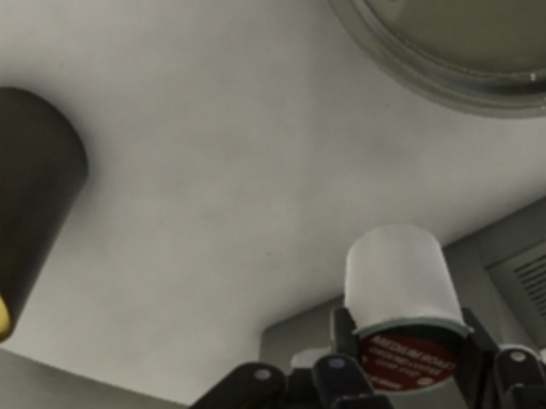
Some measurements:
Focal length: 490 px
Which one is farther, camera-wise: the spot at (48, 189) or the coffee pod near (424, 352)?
The spot at (48, 189).
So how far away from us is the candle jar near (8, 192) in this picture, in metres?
0.188 m.
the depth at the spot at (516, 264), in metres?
0.237 m.
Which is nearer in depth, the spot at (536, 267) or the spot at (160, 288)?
The spot at (536, 267).
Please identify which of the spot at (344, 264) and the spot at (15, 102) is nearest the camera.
The spot at (15, 102).
